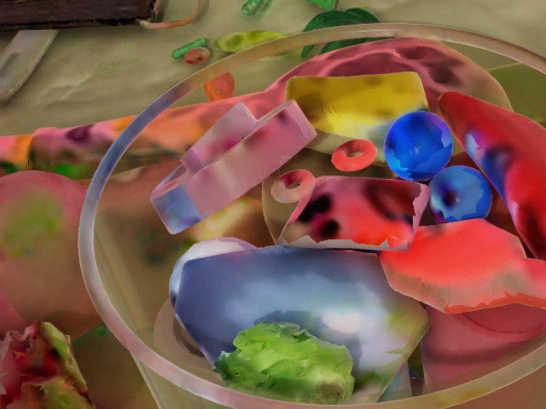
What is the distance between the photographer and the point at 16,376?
45.2 centimetres

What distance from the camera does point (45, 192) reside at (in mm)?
475

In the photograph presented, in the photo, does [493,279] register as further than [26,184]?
No

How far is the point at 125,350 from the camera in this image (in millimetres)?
512

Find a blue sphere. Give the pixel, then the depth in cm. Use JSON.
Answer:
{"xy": [425, 152], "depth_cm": 42.9}

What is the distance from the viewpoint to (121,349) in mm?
512

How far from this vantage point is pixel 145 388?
49.8cm

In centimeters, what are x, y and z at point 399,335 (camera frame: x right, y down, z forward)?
(3.3, 3.4, 39.9)

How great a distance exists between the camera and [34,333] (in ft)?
1.505

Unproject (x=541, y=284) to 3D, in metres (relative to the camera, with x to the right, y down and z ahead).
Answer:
(0.064, 0.019, 0.367)

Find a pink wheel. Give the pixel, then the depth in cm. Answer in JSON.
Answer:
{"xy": [282, 135], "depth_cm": 42.0}

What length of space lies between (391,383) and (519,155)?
0.072 meters

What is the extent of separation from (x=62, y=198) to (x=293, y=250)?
0.317 feet

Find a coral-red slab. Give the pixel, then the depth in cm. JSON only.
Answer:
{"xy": [430, 267], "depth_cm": 39.4}

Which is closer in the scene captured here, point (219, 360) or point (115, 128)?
point (219, 360)

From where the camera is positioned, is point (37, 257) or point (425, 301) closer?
point (425, 301)

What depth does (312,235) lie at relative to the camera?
40.7 centimetres

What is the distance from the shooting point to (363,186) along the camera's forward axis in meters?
0.415

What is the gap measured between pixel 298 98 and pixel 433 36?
45 mm

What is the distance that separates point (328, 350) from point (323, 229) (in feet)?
0.122
